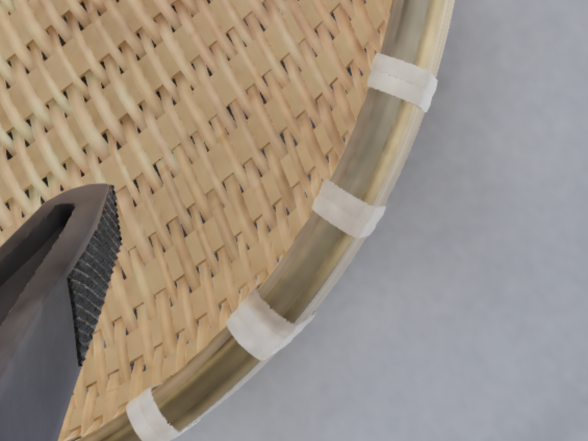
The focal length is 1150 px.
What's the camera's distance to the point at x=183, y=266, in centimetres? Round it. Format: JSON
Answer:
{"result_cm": 28}
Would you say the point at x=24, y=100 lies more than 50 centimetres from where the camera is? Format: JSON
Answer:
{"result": false}
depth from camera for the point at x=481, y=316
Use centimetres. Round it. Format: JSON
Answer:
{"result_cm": 27}
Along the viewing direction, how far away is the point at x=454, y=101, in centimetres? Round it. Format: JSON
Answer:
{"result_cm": 27}
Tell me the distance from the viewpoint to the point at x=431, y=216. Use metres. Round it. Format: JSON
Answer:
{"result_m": 0.28}
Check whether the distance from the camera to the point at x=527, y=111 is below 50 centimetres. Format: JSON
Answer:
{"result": true}
